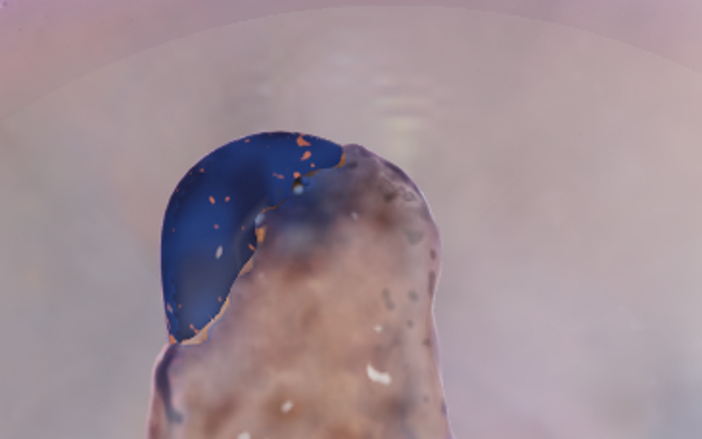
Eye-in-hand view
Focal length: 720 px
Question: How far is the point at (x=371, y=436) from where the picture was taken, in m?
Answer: Estimated at 0.163 m.

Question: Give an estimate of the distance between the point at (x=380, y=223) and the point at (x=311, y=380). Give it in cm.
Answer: I get 4.2 cm.

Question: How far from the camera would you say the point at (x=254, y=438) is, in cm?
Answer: The camera is 15.9 cm from the point at (x=254, y=438).

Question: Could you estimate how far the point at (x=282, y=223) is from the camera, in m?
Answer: It's about 0.173 m away.

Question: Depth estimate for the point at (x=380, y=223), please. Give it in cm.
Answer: About 17.6 cm.

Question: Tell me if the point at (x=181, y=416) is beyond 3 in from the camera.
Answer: Yes.

